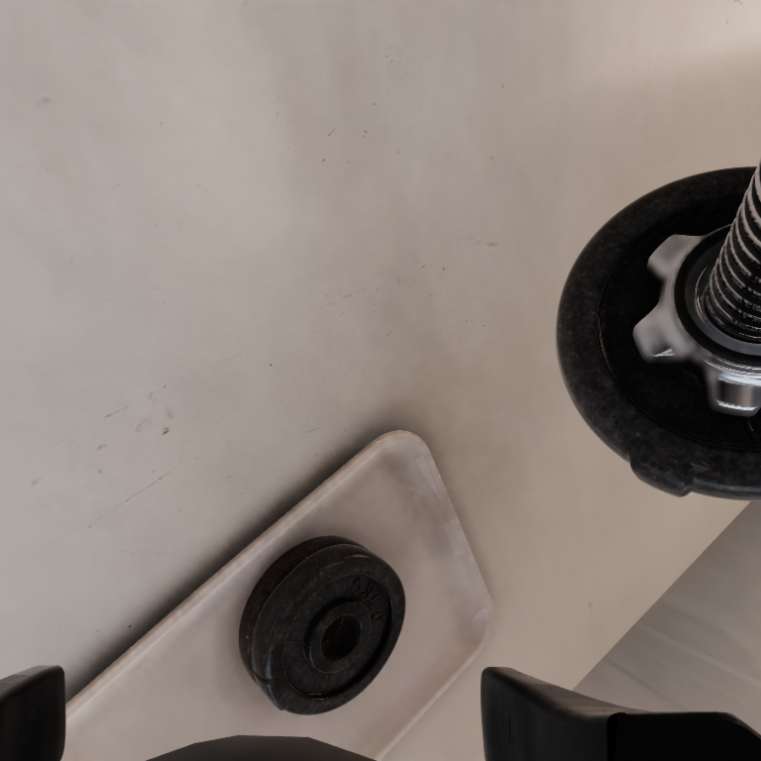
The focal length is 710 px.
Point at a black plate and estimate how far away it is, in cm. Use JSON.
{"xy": [292, 641], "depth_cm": 36.0}
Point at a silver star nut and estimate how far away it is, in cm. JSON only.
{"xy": [686, 342], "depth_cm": 17.7}
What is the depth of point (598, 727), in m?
0.11
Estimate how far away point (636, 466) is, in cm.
19.1
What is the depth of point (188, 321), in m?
0.32
